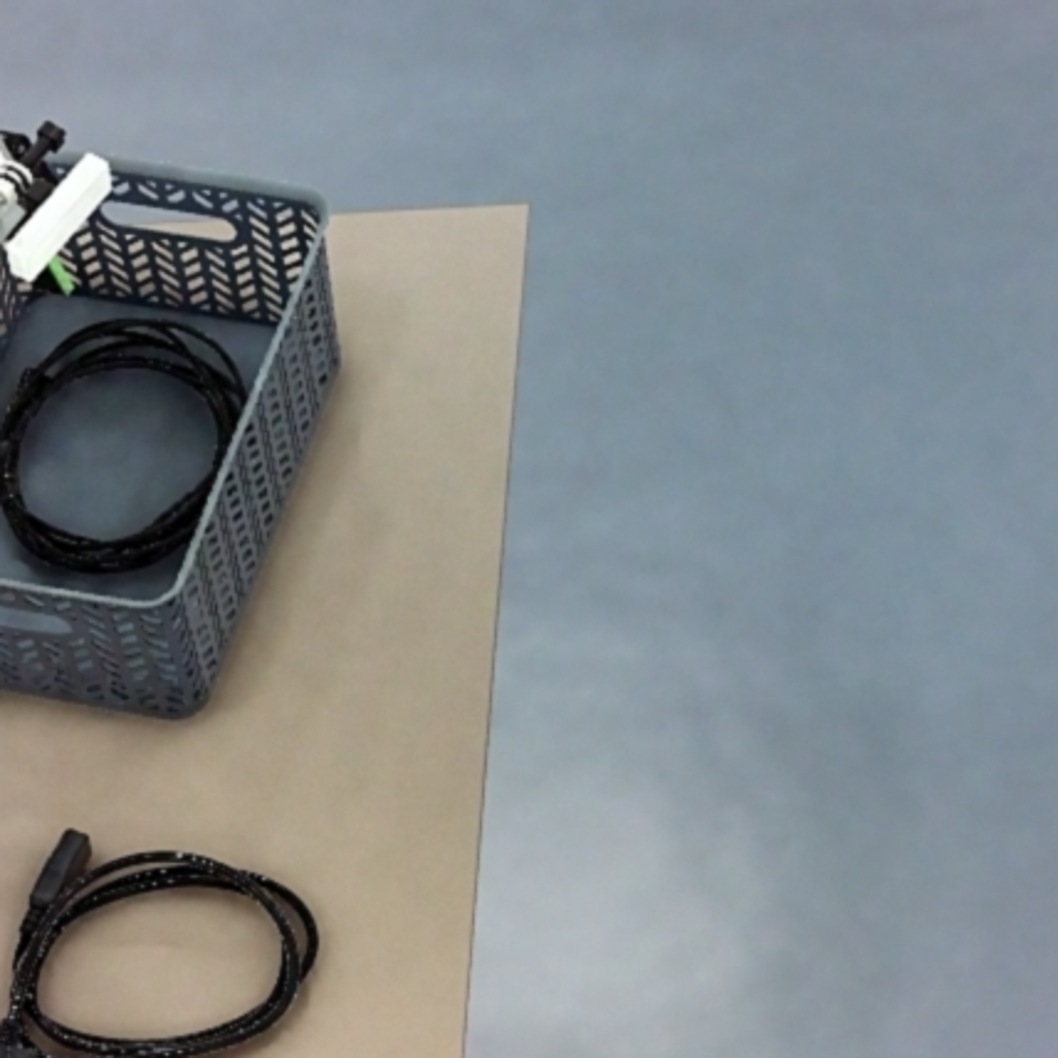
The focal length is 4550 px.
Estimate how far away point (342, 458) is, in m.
2.69
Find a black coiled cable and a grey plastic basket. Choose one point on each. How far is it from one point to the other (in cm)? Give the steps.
Black coiled cable: at (63, 866), depth ≈ 250.5 cm
Grey plastic basket: at (1, 631), depth ≈ 263.1 cm
Difference in the image plane ≈ 13.6 cm
Depth difference = 263.1 - 250.5 = 12.6 cm
Distance = sqrt(difference in the image plane^2 + depth difference^2) = sqrt(13.6^2 + 12.6^2) = 18.5 cm
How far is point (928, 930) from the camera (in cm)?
350.3
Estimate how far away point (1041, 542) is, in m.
3.71
